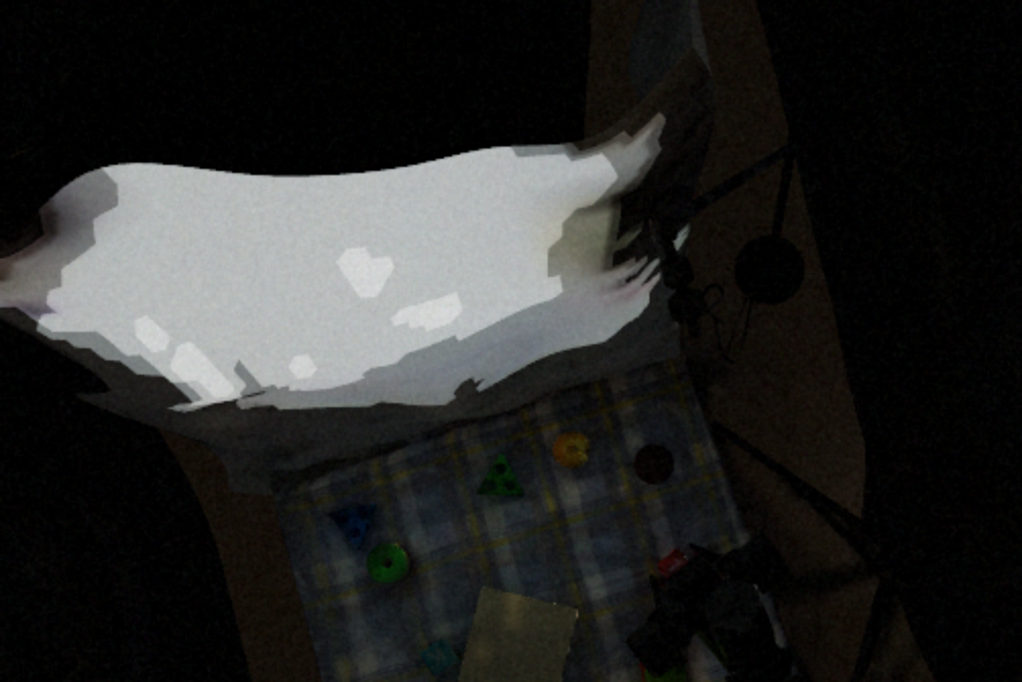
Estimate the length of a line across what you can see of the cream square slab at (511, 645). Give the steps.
Physical size ≈ 10.9 cm
Edge pixels: (470, 635), (567, 659)
Size in pixels = sqrt((567 - 470)^2 + (659 - 635)^2) = 100 px
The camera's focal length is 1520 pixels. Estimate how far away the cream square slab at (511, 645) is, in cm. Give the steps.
Depth = focal length * physical size / size in pixels = 1520 * 10.9 / 100 = 165.7 cm
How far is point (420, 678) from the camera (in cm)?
168.9
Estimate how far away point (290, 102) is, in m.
1.121
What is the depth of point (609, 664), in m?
1.687
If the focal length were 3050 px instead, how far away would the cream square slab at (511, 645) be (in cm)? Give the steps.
Depth = focal length * physical size / size in pixels = 3050 * 10.9 / 100 = 332.4 cm
